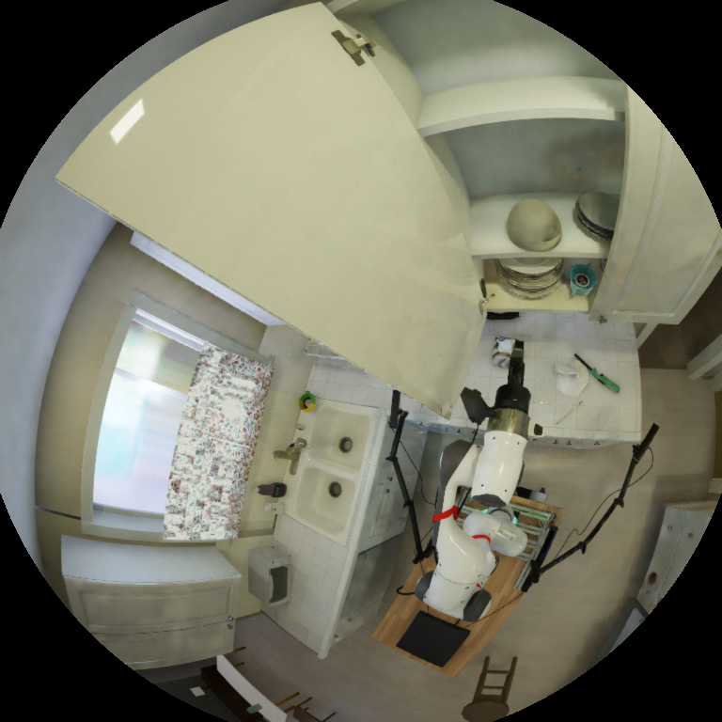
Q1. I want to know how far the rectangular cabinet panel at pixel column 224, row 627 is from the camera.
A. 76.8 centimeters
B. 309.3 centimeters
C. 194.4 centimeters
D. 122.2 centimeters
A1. A.

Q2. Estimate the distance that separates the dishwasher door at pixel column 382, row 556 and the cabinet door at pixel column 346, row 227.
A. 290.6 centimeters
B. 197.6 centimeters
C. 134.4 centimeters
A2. B.

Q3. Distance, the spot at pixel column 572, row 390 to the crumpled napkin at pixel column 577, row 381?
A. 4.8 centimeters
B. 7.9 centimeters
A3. A.

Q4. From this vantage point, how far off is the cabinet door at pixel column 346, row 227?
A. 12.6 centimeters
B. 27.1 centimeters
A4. B.

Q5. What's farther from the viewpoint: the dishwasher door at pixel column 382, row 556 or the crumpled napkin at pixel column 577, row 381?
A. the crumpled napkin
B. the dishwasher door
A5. B.

